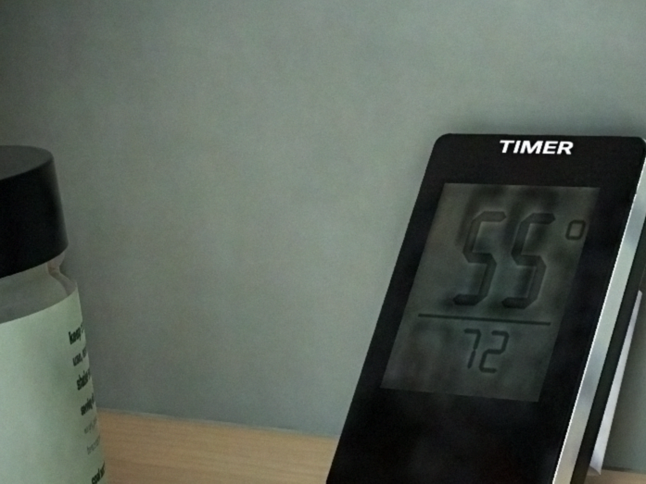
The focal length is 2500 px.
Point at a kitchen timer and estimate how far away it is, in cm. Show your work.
Position in the image: (448, 361)
Edges: (387, 288), (630, 344)
Size in the image = √((630 - 387)² + (344 - 288)²) = 249 px
Physical size ≈ 5.8 cm
Depth = focal length · physical size / size in the image = 2500 · 5.8 / 249 = 58.2 cm
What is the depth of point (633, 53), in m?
0.572
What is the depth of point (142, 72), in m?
0.664
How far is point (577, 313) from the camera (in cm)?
54.6
